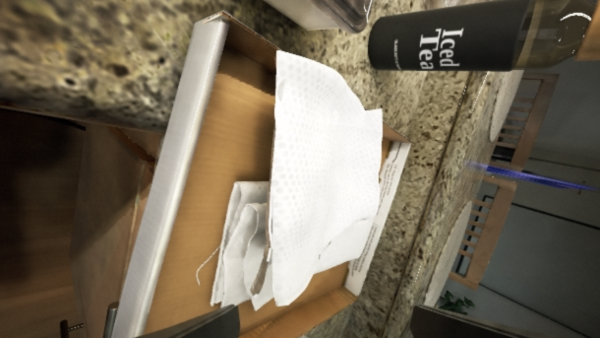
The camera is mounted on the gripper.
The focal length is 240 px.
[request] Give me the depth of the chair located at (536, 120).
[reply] 1152 mm
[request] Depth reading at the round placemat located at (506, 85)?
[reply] 551 mm
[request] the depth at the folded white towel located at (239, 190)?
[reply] 236 mm
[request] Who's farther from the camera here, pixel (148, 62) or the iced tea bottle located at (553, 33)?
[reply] The iced tea bottle located at (553, 33)
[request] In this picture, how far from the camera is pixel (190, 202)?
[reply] 209 mm
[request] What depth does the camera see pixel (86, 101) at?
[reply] 147 mm
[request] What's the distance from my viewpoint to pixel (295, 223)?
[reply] 180 mm
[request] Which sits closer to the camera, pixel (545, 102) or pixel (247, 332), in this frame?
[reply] Pixel (247, 332)
